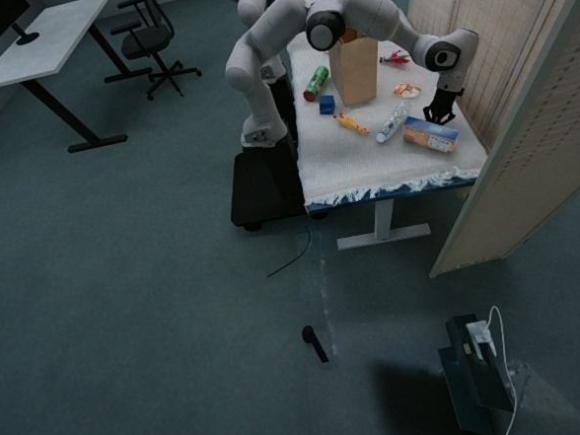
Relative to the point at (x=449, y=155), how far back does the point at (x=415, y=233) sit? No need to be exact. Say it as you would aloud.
fifty-eight centimetres

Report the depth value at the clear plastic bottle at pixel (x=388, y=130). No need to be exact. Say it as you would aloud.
one hundred nine centimetres

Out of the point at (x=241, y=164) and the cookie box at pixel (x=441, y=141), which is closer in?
the cookie box at pixel (x=441, y=141)

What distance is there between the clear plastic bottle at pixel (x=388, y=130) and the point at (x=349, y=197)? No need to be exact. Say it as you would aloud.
thirty-four centimetres

